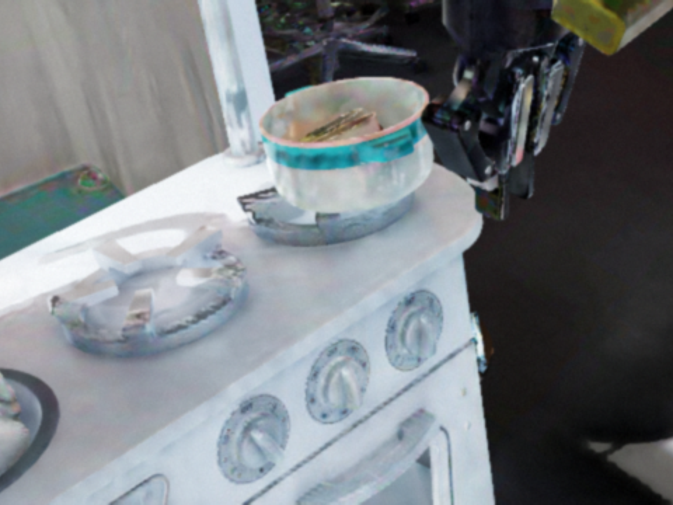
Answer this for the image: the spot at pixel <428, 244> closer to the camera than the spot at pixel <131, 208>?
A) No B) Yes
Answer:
B
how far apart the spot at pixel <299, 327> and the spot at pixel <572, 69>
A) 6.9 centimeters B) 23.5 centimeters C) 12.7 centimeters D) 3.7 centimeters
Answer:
B
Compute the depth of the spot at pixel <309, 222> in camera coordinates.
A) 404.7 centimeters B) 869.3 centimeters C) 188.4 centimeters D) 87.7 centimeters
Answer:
D
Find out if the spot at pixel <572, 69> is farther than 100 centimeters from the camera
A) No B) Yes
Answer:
A
